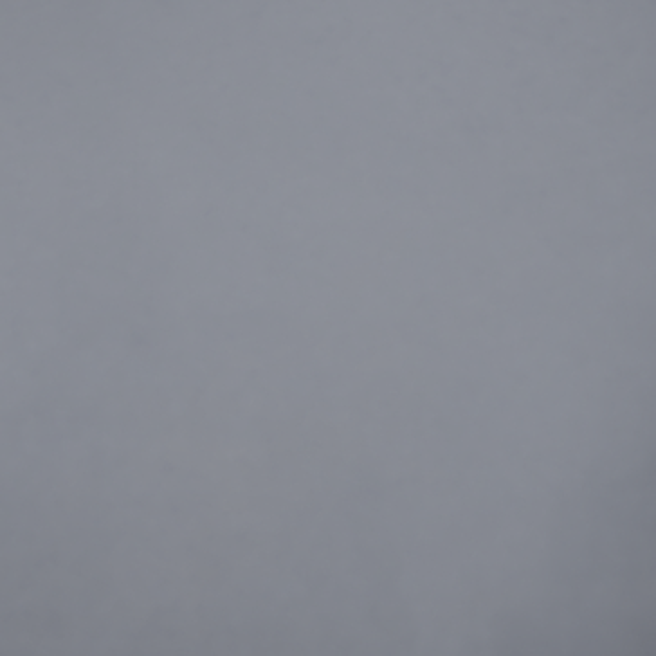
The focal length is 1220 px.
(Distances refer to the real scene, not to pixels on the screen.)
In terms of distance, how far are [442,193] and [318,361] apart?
0.025 meters

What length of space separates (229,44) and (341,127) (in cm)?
1.8

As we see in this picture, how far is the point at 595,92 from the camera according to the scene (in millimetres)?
143

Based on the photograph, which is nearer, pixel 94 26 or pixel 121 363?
pixel 121 363

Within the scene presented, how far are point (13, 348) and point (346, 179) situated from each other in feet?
0.134

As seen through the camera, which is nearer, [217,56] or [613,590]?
[613,590]

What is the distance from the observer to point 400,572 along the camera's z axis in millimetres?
114

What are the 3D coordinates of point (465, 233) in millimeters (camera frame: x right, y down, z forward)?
(15, -10, 133)

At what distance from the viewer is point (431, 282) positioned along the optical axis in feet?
0.426

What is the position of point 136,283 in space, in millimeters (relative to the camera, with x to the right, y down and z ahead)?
(-20, -5, 129)

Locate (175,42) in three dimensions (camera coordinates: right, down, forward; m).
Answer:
(-0.018, -0.034, 0.146)

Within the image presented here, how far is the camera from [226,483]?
0.387 feet

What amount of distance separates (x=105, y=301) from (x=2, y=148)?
0.080 ft

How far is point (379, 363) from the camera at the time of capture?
12.5 centimetres

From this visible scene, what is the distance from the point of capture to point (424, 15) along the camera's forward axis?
0.149 m

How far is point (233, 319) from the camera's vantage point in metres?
0.127

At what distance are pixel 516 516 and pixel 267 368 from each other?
0.095 feet

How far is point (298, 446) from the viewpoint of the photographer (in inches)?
4.73

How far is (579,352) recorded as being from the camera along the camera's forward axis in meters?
0.126

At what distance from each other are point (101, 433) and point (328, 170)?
4.0 centimetres
